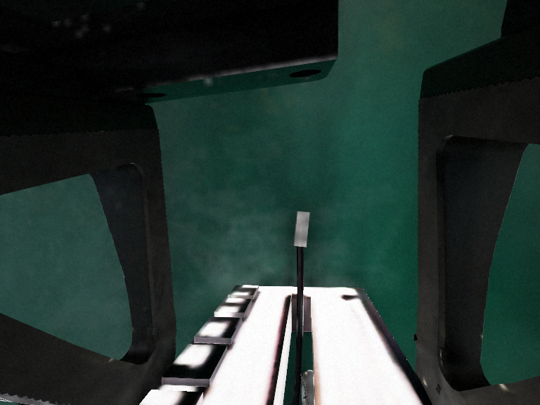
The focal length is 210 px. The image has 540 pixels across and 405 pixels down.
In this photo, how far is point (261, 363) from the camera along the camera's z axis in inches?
2.46

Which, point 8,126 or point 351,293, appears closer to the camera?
point 8,126

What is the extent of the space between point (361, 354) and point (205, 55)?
8.7 centimetres

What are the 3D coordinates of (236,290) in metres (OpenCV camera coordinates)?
(-0.017, 0.046, 0.112)

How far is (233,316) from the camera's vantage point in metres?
0.088

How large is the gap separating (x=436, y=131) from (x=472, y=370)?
0.048 metres

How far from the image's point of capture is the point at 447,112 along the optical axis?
41 mm

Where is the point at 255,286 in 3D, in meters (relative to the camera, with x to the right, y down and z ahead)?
(-0.008, 0.046, 0.117)

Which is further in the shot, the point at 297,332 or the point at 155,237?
the point at 297,332

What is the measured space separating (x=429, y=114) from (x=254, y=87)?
41 millimetres

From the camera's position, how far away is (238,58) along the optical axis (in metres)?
0.038

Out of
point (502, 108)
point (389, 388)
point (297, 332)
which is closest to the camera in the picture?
point (502, 108)

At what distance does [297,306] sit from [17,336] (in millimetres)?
93

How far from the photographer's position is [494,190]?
43 mm

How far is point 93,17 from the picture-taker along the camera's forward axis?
0.104 ft

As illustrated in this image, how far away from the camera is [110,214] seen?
58 mm

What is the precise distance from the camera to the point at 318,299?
10.5 cm

